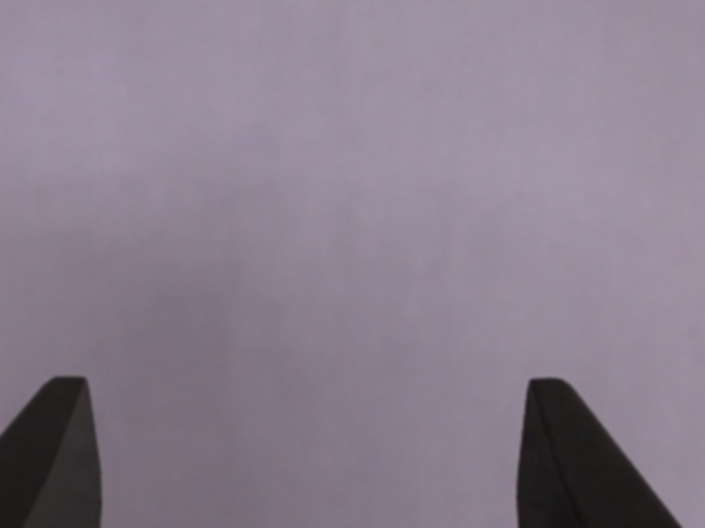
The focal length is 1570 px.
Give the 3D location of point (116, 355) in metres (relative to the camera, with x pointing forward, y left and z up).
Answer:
(0.220, 0.033, -0.013)

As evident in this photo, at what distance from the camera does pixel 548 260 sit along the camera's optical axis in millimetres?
218

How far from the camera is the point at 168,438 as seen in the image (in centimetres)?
22.2

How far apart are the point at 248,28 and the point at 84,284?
42 mm

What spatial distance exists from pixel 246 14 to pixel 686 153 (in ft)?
0.206

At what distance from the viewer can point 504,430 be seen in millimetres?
222

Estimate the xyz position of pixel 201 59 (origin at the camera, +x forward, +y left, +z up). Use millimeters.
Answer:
(213, 20, 28)

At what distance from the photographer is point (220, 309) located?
0.717 ft

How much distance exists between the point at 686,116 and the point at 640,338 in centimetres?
3.1

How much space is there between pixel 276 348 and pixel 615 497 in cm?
11.7

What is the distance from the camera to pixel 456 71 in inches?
8.39

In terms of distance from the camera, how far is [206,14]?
211 mm

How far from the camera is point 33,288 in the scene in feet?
0.715

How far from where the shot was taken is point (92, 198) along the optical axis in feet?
0.708

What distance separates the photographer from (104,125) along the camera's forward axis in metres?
0.214

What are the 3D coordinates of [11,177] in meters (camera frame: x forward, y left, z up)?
(0.215, 0.047, 0.012)

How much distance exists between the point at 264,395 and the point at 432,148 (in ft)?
0.138
